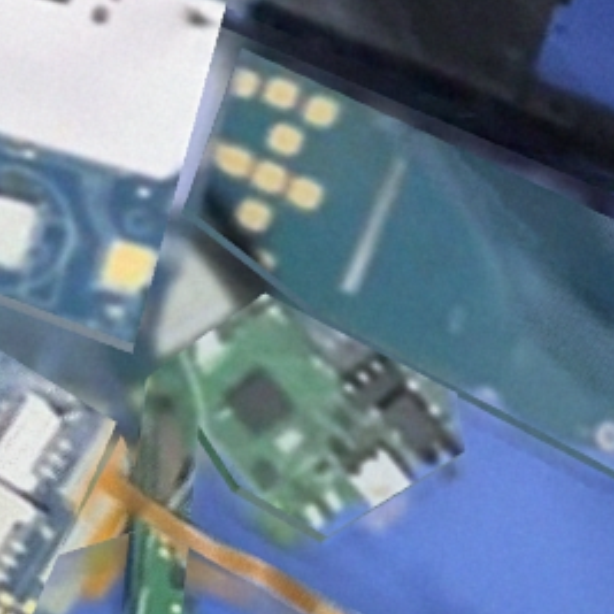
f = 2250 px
[INFO] point-to-point distance the teal circuit board near (587,385)–the green circuit board near (366,435): 3.7 cm
[INFO] the green circuit board near (366,435) camera distance: 33.5 cm
[INFO] the teal circuit board near (587,385) depth value: 34.8 cm
